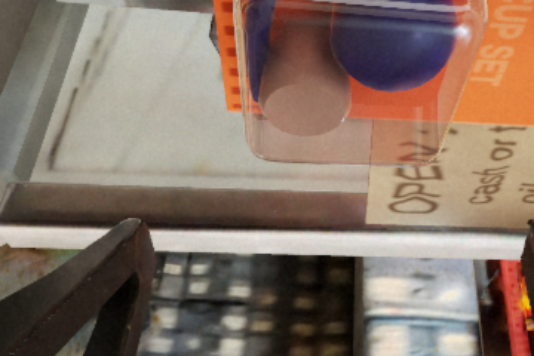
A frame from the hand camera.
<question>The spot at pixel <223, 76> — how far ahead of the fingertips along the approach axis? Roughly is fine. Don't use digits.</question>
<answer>Three inches</answer>
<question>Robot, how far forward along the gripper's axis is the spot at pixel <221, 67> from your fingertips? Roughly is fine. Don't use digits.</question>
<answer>Three inches</answer>
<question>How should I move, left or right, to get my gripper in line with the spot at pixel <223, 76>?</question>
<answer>Left</answer>
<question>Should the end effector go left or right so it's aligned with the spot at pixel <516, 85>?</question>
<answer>Right</answer>
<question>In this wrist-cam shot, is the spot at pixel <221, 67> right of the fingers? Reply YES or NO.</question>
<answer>NO</answer>
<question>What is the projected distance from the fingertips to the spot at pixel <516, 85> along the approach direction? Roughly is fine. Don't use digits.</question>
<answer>Three inches</answer>
